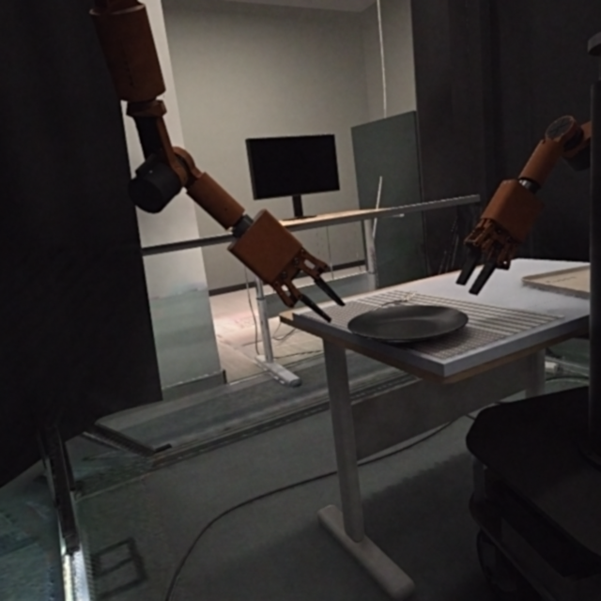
* **farther one between the beige rectangular tray at (570,282) and the black round plate at (385,330):** The beige rectangular tray
* **depth reading for the spot at pixel (161,600):** 3.6 ft
* **the spot at pixel (27,373) range from camera:** 4.6 ft
* **nearer of the spot at pixel (574,355) and the spot at pixel (83,202):** The spot at pixel (83,202)
* **line length the beige rectangular tray at (570,282) to the spot at pixel (26,445):** 5.3 ft
